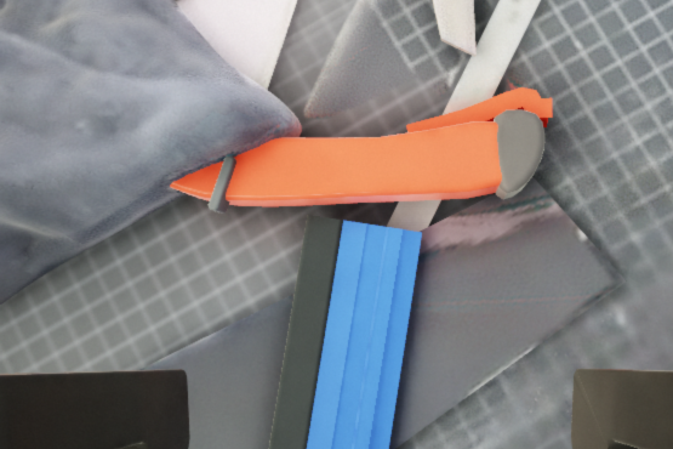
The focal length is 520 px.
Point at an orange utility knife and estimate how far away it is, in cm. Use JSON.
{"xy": [411, 166], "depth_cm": 17.7}
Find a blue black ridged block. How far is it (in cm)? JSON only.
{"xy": [363, 333], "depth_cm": 18.5}
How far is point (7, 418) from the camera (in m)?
0.05
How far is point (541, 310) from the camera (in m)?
0.19
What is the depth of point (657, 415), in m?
0.06
